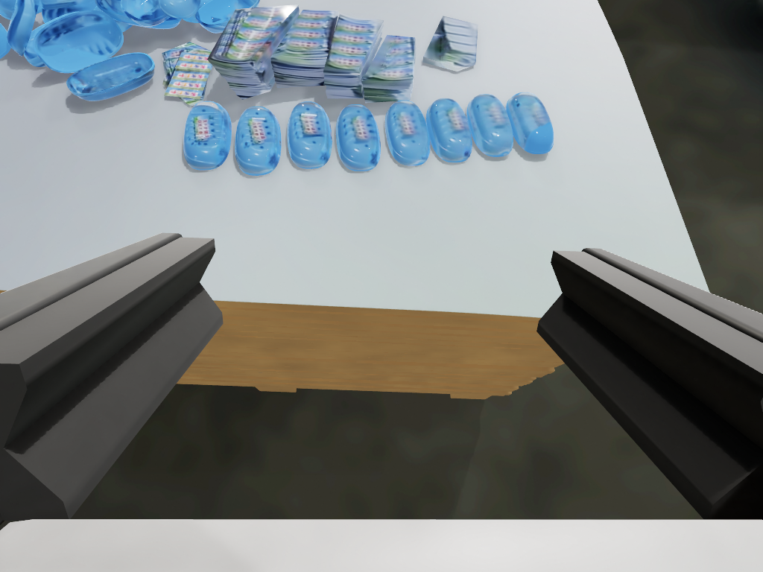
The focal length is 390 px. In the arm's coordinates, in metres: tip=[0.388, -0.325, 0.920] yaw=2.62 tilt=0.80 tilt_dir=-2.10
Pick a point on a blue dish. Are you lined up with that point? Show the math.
Blue dish: pixel (358, 154)
Where the gripper would land if lowered straight down: (356, 450)
Error right in the image ≈ -0.011 m
Error up in the image ≈ 0.319 m
Image right, in the arm's axes = (cos(yaw), sin(yaw)) = (cos(2.62), sin(2.62)) = (-0.867, 0.498)
Image up, in the arm's axes = (-sin(yaw), cos(yaw)) = (-0.498, -0.867)
Move = error right · image right + error up · image up = -0.011 · (-0.867, 0.498) + 0.319 · (-0.498, -0.867) = (-0.149, -0.282) m
Goal = tip + move = (0.388, -0.325) + (-0.149, -0.282) = (0.239, -0.607) m
Length of the move = √((-0.149)² + (-0.282)²) = 0.319 m
Lined up (within 0.02 m)? 0.319 ≥ 0.02, so no
